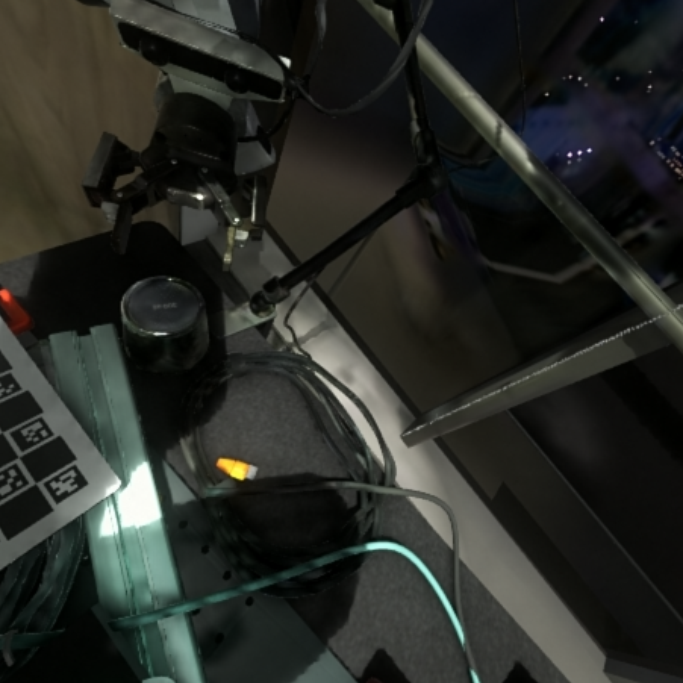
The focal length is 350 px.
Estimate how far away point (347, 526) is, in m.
0.299
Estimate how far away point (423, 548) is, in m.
0.344
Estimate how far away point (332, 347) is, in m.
1.277
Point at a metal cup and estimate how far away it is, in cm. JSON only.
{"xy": [170, 308], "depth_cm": 28.4}
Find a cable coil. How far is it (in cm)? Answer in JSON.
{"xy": [217, 503], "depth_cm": 27.2}
